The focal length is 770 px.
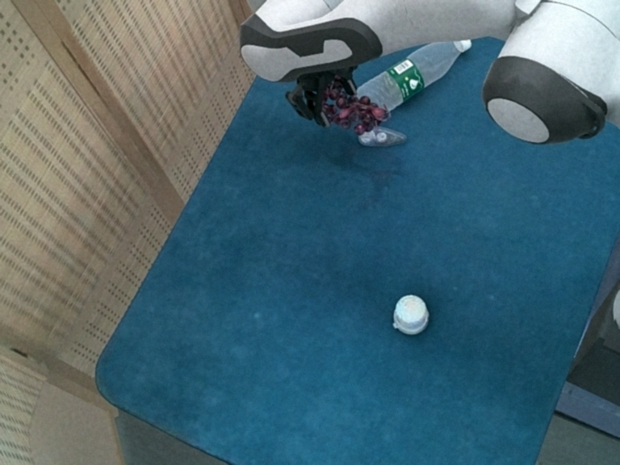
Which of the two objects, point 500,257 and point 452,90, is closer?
point 500,257

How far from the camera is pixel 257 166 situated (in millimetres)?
1399

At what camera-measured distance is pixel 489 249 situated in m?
1.279

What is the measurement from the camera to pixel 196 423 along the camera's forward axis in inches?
48.68

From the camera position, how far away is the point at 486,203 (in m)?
1.311

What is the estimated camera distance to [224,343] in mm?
1281

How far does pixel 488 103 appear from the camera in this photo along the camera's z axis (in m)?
0.758

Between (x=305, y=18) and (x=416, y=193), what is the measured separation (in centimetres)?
44.7

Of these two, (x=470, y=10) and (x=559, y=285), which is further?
(x=559, y=285)

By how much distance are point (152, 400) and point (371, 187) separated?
0.516 m

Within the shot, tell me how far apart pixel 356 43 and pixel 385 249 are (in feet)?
1.666

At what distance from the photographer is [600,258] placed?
1.248m

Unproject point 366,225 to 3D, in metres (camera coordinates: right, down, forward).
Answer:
(0.096, -0.012, 1.326)

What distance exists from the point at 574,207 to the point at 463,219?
0.183 meters

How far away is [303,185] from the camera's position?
1372mm

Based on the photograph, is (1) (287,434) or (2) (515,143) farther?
(2) (515,143)

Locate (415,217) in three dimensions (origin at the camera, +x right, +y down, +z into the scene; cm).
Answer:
(18.0, -2.5, 132.0)
